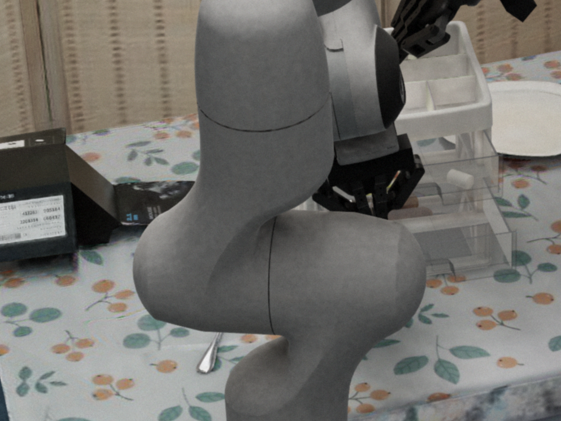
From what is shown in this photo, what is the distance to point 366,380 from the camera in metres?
2.354

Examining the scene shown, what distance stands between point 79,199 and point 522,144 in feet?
1.925

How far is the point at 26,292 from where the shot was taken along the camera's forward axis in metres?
2.537

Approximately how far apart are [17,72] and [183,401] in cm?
84.7

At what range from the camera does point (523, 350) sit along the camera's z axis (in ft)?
7.841

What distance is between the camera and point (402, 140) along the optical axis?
222.4 centimetres

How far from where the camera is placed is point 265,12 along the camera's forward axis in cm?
170.2

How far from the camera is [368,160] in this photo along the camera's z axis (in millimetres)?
2214

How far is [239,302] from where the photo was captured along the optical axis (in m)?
1.866

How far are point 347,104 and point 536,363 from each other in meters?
0.436

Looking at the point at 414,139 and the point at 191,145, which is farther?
the point at 191,145

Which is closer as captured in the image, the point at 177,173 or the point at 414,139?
the point at 414,139

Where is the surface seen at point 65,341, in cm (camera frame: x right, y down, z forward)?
(-24.1, 14.7, 244.6)

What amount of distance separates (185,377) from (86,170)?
15.07 inches

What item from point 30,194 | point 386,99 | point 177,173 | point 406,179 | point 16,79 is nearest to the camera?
point 386,99

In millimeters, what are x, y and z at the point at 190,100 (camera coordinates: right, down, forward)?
(-129, -158, 3128)

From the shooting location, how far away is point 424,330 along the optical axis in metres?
2.433
